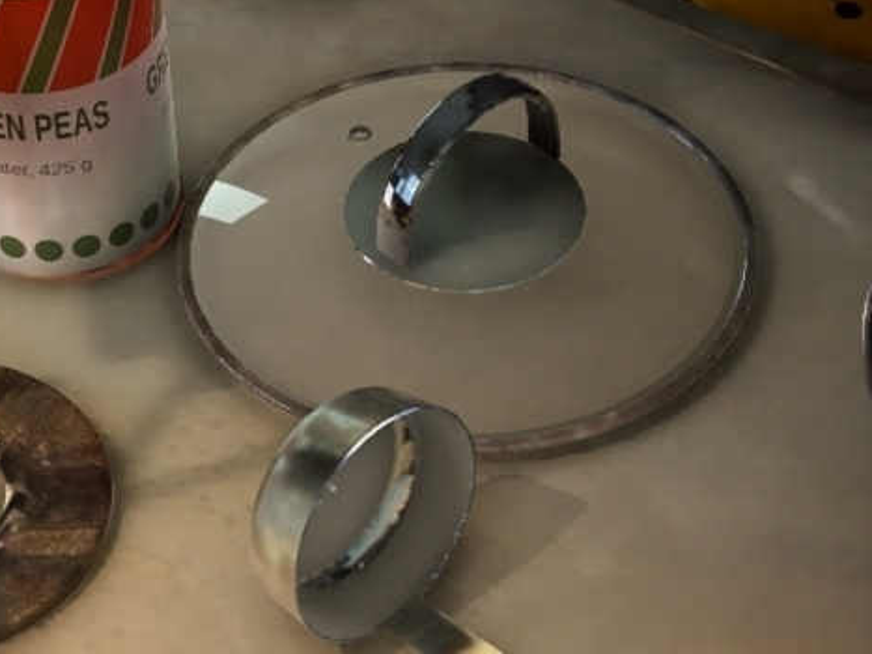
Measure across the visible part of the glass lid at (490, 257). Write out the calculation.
Real span ≈ 17.2 cm
Edge pixels: (190, 197), (748, 310)
Span in the image = sqrt((748 - 190)^2 + (310 - 197)^2) = 569 px
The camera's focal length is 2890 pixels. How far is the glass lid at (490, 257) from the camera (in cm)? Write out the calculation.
Depth = focal length * real span / span in the image = 2890 * 17.2 / 569 = 87.4 cm
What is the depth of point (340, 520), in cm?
77.3
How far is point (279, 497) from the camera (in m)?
0.732
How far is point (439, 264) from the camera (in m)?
0.839
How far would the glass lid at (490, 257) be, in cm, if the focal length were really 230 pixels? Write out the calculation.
Depth = focal length * real span / span in the image = 230 * 17.2 / 569 = 7.0 cm
